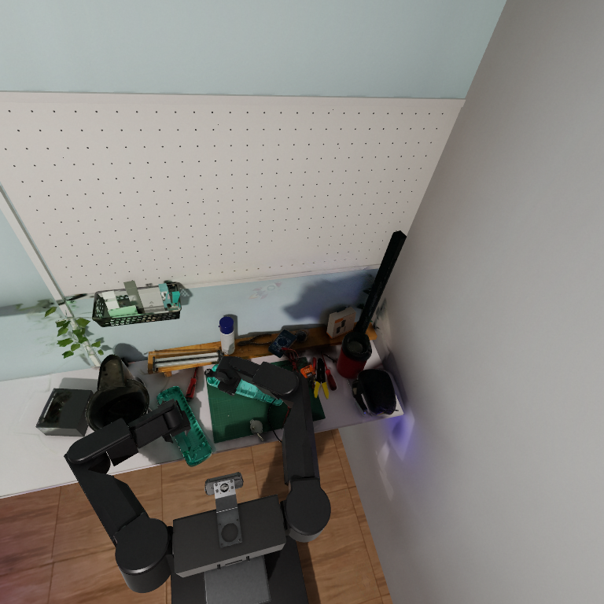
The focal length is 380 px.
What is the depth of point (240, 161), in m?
1.03
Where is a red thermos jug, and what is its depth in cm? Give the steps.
Pixel: (360, 353)
Endpoints: (340, 352), (368, 359)
Size in the image = sqrt((368 - 340)**2 + (359 - 352)**2) = 29 px
True size ~ 12.0 cm
Distance from the camera = focal length * true size / size in the image = 380 * 12.0 / 29 = 157.2 cm
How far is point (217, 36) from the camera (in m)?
0.80
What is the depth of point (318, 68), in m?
0.90
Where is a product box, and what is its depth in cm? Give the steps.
Pixel: (344, 324)
Endpoints: (327, 327), (355, 315)
Size in the image = sqrt((355 - 327)**2 + (327 - 315)**2) = 30 px
True size ~ 13.9 cm
Distance from the camera = focal length * true size / size in the image = 380 * 13.9 / 30 = 176.1 cm
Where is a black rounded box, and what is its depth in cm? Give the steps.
Pixel: (381, 381)
Endpoints: (368, 369), (377, 415)
Size in the image = sqrt((377 - 368)**2 + (415 - 369)**2) = 47 px
True size ~ 19.6 cm
Distance from the camera = focal length * true size / size in the image = 380 * 19.6 / 47 = 158.5 cm
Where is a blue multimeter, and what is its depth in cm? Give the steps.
Pixel: (278, 347)
Endpoints: (273, 354), (290, 332)
Size in the image = sqrt((290 - 273)**2 + (354 - 332)**2) = 28 px
True size ~ 13.1 cm
Distance from the camera = focal length * true size / size in the image = 380 * 13.1 / 28 = 177.8 cm
